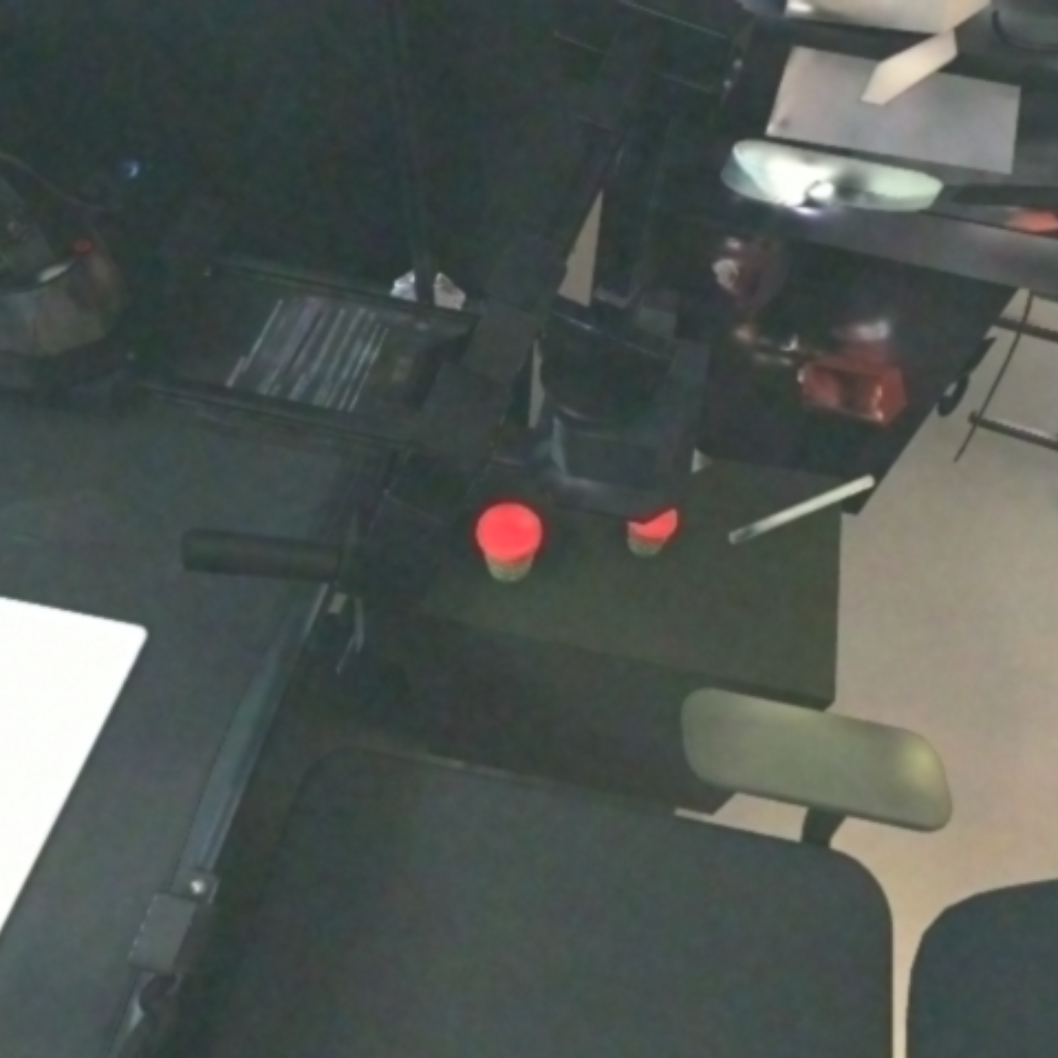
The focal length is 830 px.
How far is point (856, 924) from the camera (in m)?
0.753
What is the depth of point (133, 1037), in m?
0.497
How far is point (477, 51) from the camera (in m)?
0.659
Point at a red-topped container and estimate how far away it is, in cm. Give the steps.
Location: (510, 523)
Edges: (498, 505), (525, 575)
Apparent size = sqrt((525 - 498)^2 + (575 - 505)^2) = 75 px
Real size: about 8.3 cm
Distance = focal length * real size / apparent size = 830 * 8.3 / 75 = 91.9 cm
